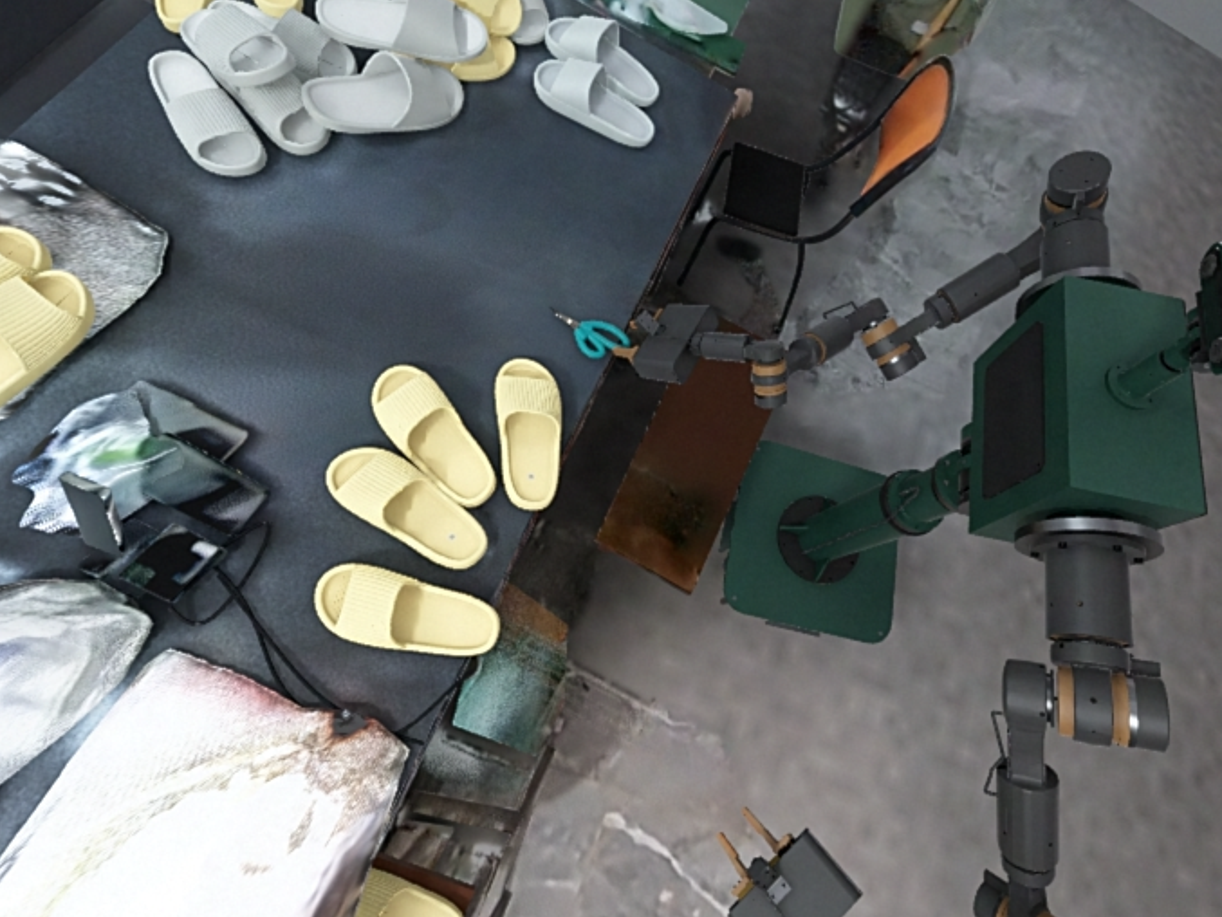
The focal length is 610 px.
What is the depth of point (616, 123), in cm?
123.5
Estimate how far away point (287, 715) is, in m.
0.814
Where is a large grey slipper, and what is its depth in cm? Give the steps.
Location: (390, 105)
Endpoints: (301, 95), (461, 87)
Span in the image = √((461 − 301)² + (95 − 87)²) = 160 px
Physical span ≈ 28.2 cm
Distance from the camera = focal length × physical span / span in the image = 610 × 28.2 / 160 = 107.5 cm
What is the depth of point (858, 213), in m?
1.650
